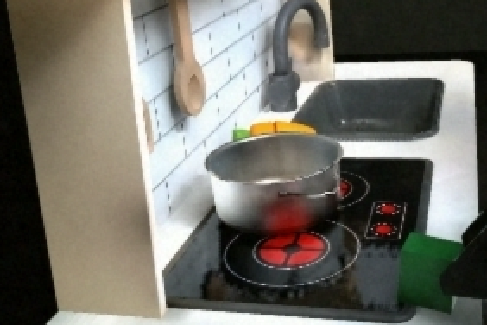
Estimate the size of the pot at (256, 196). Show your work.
Actual span ≈ 11.0 cm
Opposite edges: (212, 183), (341, 183)
Apparent span = 341 - 212 = 129 px
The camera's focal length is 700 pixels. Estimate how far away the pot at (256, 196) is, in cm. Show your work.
Distance = focal length × actual span / apparent span = 700 × 11.0 / 129 = 59.7 cm
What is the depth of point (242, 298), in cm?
49.2
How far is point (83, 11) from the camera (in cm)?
43.1
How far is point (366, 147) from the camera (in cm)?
76.0
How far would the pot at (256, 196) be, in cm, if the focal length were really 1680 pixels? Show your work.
Distance = focal length × actual span / apparent span = 1680 × 11.0 / 129 = 143.3 cm
